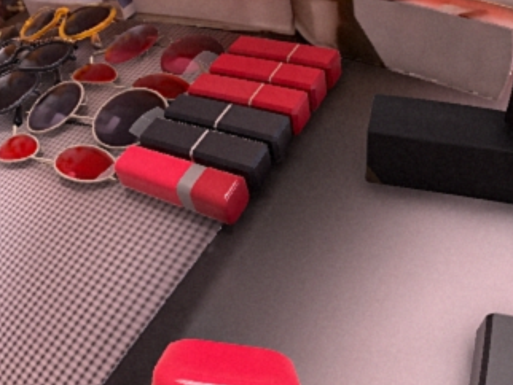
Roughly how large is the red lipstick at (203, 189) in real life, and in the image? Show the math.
Physical size ≈ 3.6 cm
Edges: (180, 181), (246, 204)
Apparent size = √((246 - 180)² + (204 - 181)²) = 70 px
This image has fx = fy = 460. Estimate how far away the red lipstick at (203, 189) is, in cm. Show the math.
Distance from the camera = focal length · physical size / apparent size = 460 · 3.6 / 70 = 23.7 cm
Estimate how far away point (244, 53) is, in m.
0.294
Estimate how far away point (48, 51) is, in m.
0.359
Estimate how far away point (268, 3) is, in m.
0.315
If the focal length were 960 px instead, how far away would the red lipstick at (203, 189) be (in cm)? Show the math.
Distance from the camera = focal length · physical size / apparent size = 960 · 3.6 / 70 = 49.4 cm
